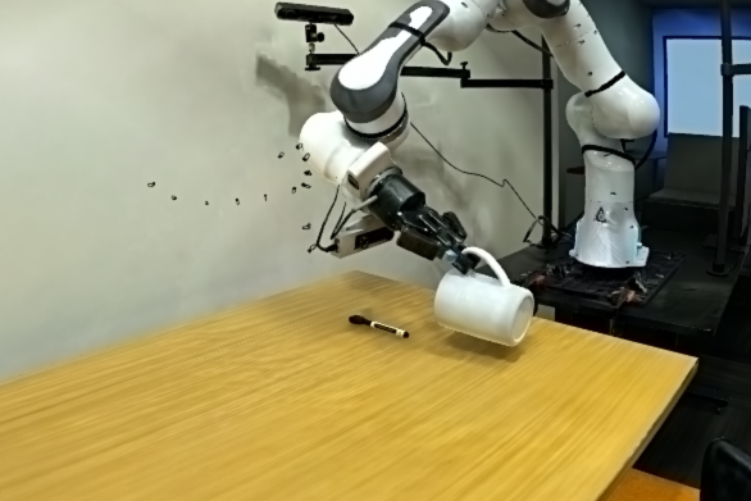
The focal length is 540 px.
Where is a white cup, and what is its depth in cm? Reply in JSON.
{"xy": [496, 320], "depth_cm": 70.2}
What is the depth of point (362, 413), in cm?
62.1
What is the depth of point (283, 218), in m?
1.213
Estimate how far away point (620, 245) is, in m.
1.106
